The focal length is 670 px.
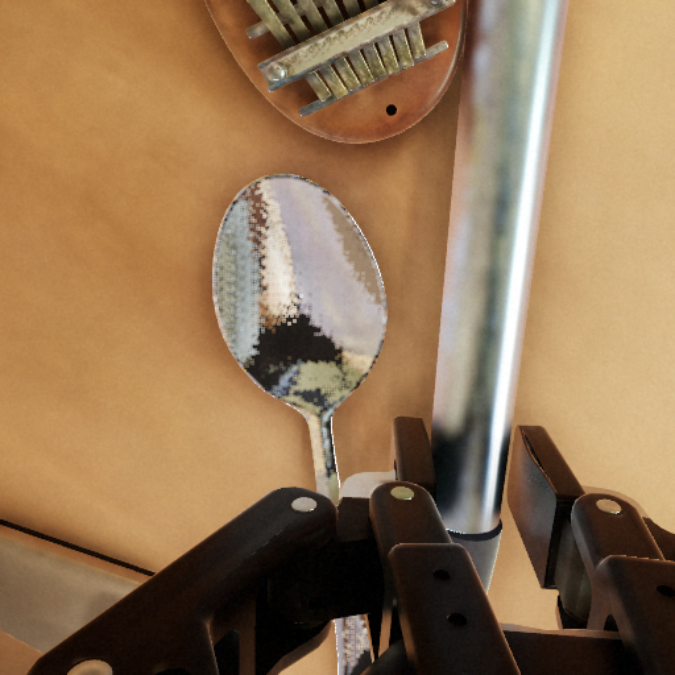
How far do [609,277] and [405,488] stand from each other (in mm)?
83

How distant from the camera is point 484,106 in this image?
0.136 meters

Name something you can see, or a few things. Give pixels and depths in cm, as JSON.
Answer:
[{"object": "spatula", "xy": [508, 231], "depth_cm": 13.9}, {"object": "silver spoon", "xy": [285, 249], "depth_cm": 15.9}]

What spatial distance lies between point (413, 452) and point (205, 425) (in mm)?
64

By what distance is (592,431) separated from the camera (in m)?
0.180

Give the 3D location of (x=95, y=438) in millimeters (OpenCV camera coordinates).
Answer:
(-67, 28, 185)

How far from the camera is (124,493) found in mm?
190

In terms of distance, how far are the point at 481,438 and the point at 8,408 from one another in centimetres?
12.7

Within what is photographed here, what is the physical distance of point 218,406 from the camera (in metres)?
0.181

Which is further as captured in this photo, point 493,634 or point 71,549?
point 71,549

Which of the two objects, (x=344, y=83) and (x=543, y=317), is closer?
(x=344, y=83)

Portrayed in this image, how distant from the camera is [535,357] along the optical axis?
0.175 metres

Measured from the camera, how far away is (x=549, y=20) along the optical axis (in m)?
0.131

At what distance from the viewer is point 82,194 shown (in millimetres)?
167

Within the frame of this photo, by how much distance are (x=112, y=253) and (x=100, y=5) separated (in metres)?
0.057

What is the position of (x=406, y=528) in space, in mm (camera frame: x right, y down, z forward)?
(12, 32, 112)

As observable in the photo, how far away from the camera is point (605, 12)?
0.497ft

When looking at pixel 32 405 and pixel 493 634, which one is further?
pixel 32 405
